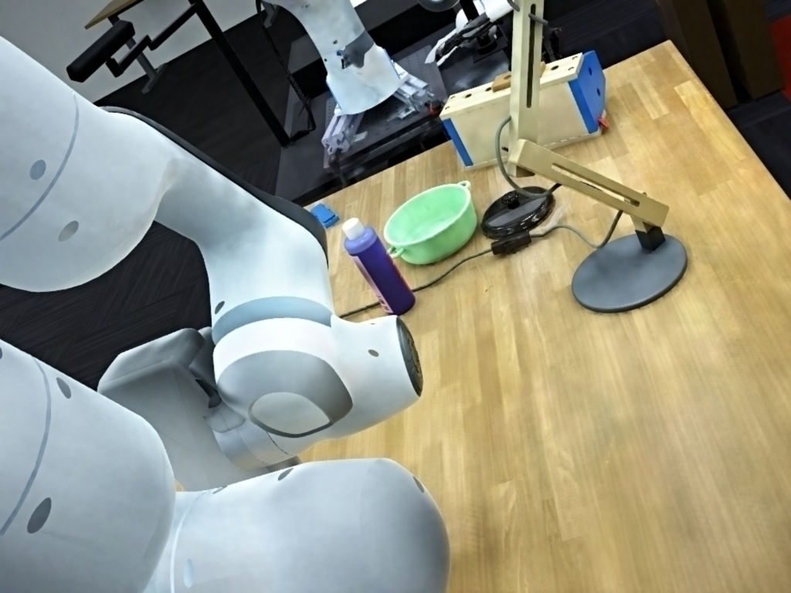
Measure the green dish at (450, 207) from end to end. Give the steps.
Actual size ≈ 15.1 cm
Opposite edges: (384, 237), (475, 214)
Apparent size = sqrt((475 - 384)^2 + (237 - 214)^2) = 94 px
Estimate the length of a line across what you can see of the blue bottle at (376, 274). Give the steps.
Actual size ≈ 4.9 cm
Opposite edges: (366, 281), (394, 263)
Apparent size = sqrt((394 - 366)^2 + (281 - 263)^2) = 33 px
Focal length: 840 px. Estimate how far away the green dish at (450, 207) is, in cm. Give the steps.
Distance from the camera = focal length * actual size / apparent size = 840 * 15.1 / 94 = 134.9 cm
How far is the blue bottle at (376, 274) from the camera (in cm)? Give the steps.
Distance from the camera = focal length * actual size / apparent size = 840 * 4.9 / 33 = 124.7 cm
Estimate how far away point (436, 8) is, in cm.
150.0
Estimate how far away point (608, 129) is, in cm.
138.8
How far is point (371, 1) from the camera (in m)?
2.474
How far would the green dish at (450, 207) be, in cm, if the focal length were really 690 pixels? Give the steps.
Distance from the camera = focal length * actual size / apparent size = 690 * 15.1 / 94 = 110.8 cm
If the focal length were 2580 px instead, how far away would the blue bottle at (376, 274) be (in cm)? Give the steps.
Distance from the camera = focal length * actual size / apparent size = 2580 * 4.9 / 33 = 383.1 cm
